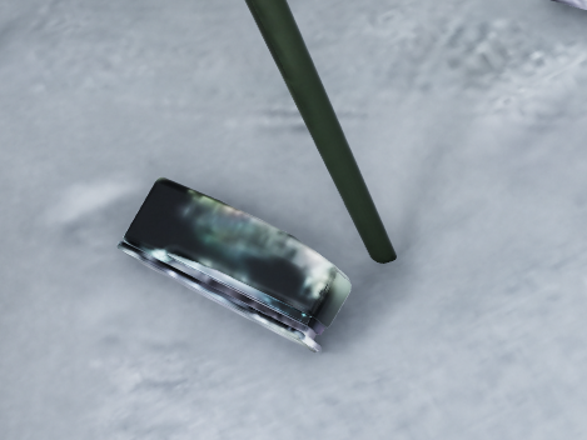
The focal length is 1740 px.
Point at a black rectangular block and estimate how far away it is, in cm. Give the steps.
Pixel: (204, 263)
Opposite edges: (216, 302), (259, 218)
Size in pixels = √((259 − 216)² + (302 − 218)²) = 94 px
Real size ≈ 6.0 cm
Distance from the camera = focal length × real size ÷ size in pixels = 1740 × 6.0 ÷ 94 = 111.1 cm
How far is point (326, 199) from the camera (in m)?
1.177
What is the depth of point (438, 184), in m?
1.155
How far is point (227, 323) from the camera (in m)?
1.138
